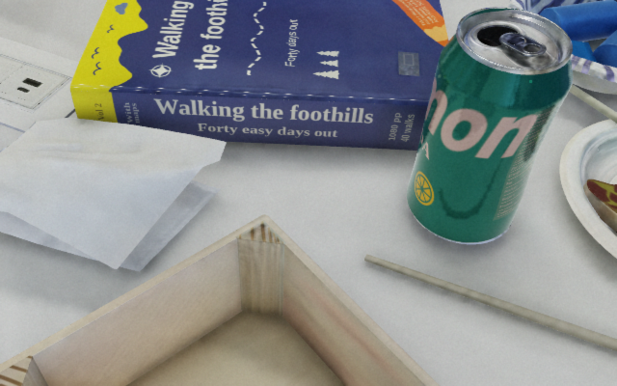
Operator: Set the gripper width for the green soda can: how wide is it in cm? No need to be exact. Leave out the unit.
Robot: 6
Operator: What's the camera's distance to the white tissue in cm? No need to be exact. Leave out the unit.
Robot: 32
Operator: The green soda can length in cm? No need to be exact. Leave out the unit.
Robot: 13
